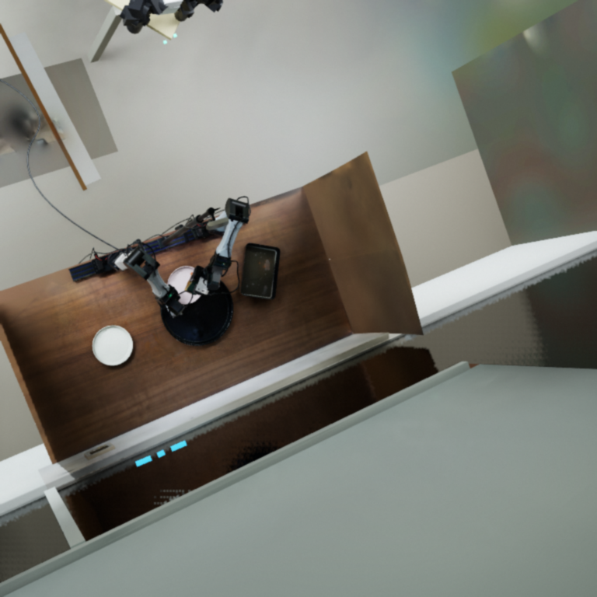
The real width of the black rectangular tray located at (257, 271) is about 0.18 m.
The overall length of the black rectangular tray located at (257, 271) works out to 0.27 m.
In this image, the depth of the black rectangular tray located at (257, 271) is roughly 3.92 m.
